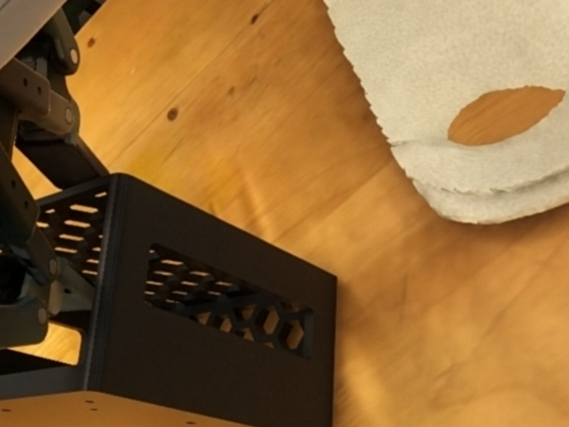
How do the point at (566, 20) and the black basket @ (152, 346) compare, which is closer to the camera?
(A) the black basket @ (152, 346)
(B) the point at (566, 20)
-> A
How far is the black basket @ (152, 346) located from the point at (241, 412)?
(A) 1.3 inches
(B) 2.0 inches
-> B
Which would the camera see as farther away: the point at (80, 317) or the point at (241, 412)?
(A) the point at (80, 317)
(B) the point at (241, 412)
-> A
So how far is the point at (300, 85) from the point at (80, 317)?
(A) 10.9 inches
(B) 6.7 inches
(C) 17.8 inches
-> B
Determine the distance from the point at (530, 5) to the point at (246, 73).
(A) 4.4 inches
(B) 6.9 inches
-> B
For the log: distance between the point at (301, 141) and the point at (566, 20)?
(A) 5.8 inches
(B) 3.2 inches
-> A
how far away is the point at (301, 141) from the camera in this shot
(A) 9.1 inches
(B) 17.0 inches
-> B
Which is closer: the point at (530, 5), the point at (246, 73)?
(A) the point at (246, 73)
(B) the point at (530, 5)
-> B
